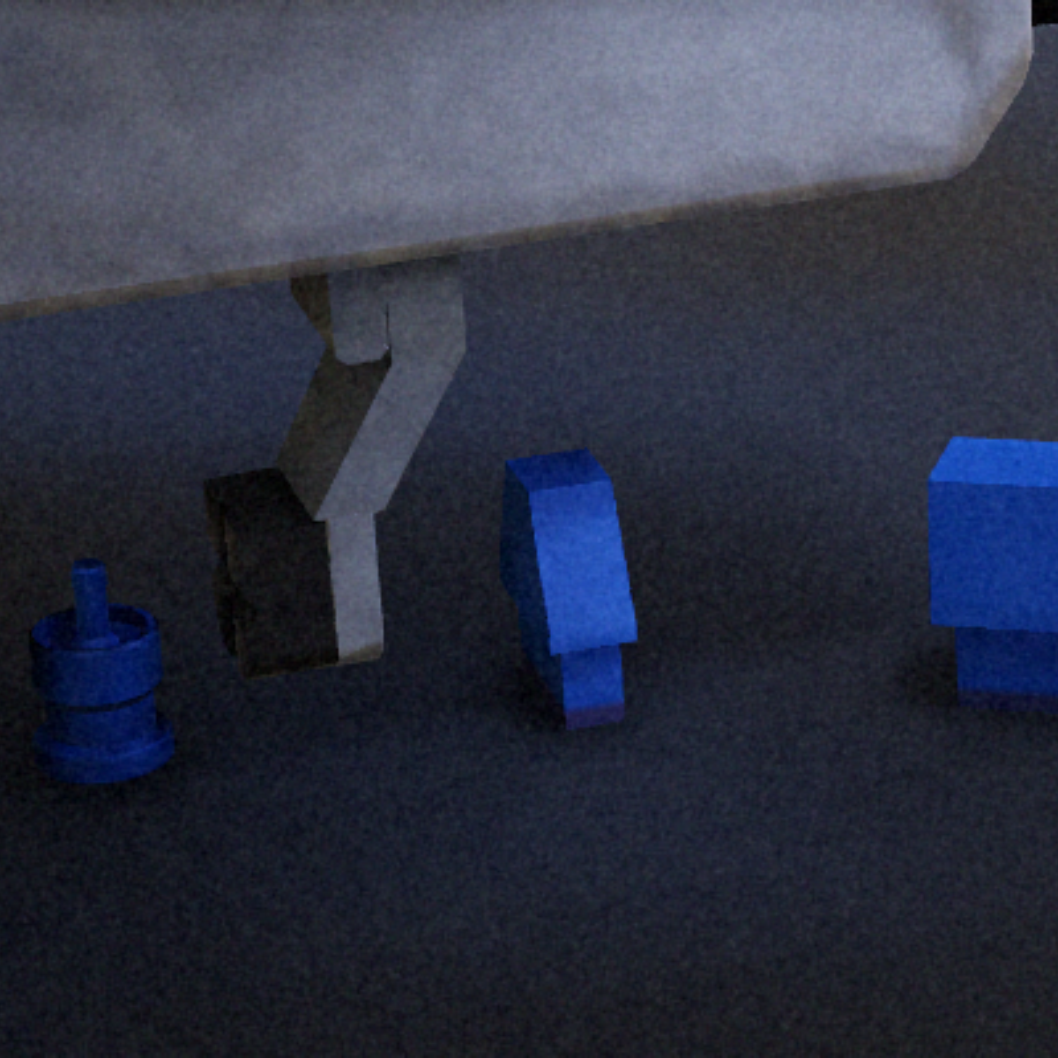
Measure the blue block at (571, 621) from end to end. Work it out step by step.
Real span ≈ 2.9 cm
Edges: (542, 455), (590, 726)
Span in the image = √((590 - 542)² + (726 - 455)²) = 275 px
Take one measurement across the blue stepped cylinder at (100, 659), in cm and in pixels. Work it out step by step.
Real span ≈ 2.4 cm
Edges: (97, 558), (104, 785)
Span in the image = √((104 - 97)² + (785 - 558)²) = 227 px
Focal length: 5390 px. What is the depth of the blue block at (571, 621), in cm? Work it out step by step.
Distance from the camera = focal length × real span / span in the image = 5390 × 2.9 / 275 = 56.8 cm
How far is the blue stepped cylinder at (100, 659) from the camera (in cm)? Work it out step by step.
Distance from the camera = focal length × real span / span in the image = 5390 × 2.4 / 227 = 57.0 cm
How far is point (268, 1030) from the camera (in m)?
0.512
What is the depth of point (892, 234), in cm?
71.2
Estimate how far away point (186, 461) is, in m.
0.649
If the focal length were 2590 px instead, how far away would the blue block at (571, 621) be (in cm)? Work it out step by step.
Distance from the camera = focal length × real span / span in the image = 2590 × 2.9 / 275 = 27.3 cm
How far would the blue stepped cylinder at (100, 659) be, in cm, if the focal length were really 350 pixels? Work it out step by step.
Distance from the camera = focal length × real span / span in the image = 350 × 2.4 / 227 = 3.7 cm
